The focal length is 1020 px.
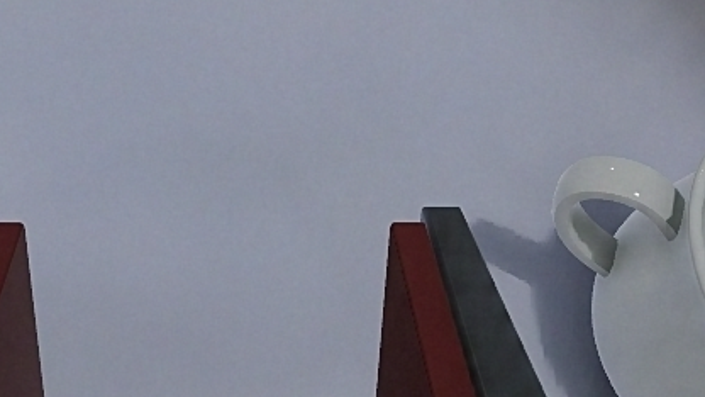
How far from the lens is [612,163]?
9.73 inches

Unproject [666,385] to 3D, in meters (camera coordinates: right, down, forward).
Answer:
(0.073, 0.044, 0.256)

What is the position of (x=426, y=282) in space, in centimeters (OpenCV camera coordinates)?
(0.6, 0.7, 8.5)

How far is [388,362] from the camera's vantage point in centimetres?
9.5

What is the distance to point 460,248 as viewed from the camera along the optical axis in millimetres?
89

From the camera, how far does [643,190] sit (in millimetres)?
244

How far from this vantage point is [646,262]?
0.260 meters

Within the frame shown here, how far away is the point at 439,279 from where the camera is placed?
0.086m

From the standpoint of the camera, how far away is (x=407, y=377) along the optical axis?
0.085 meters

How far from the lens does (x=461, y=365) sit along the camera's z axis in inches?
3.04

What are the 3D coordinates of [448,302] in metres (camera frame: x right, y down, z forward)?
(0.007, 0.008, 0.083)

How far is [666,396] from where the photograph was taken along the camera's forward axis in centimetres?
25.8
